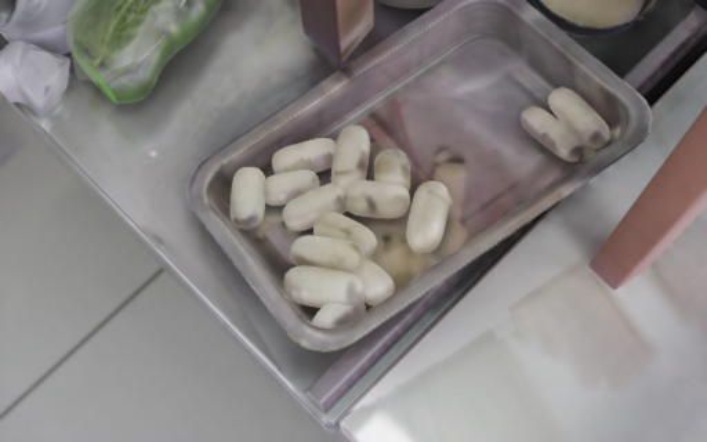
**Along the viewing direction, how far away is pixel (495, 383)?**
69.4 centimeters

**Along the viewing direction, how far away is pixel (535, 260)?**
72.3 centimeters

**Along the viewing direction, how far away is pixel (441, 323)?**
70.9 centimeters

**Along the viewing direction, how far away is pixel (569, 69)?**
76.1 centimeters

